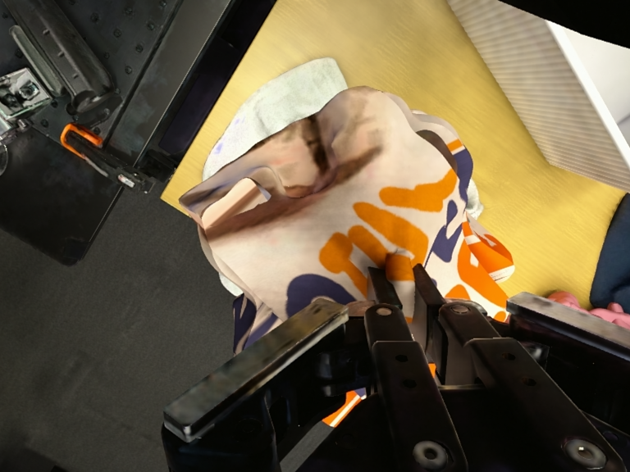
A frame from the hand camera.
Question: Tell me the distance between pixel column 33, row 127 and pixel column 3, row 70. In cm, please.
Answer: 6.2

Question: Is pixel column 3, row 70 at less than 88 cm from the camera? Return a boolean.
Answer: true

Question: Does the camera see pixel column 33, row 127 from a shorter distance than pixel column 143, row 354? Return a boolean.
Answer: true

